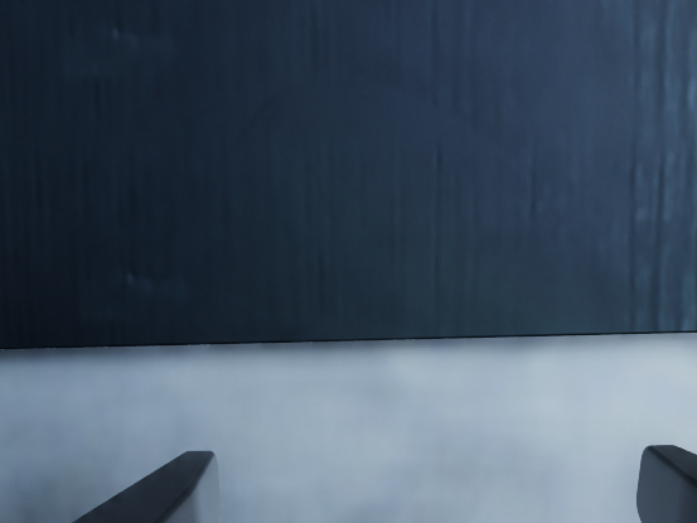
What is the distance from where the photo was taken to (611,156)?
0.124 metres

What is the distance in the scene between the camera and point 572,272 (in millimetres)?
125

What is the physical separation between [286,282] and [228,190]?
0.017m

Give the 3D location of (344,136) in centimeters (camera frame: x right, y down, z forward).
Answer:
(-0.1, -1.9, 12.4)

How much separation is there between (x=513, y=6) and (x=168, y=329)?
0.075 m

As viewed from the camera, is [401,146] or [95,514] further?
[401,146]

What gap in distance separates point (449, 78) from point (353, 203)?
2.5 cm

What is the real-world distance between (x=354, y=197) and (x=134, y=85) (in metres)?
0.039

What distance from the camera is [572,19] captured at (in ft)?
0.405

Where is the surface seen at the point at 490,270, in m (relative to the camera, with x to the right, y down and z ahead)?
(0.023, 0.002, 0.125)

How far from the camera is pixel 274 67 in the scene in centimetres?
12.4

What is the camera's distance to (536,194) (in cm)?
12.5

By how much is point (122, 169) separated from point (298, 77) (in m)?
0.031

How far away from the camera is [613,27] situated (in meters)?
0.124

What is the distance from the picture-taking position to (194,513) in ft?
0.298

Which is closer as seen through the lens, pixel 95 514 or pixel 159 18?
pixel 95 514

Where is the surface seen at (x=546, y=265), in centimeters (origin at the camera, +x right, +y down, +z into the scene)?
(3.2, 0.1, 12.5)

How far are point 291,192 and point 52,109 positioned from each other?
40mm

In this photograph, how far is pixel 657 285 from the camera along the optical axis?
0.410 feet

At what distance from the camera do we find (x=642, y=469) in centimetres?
10.6
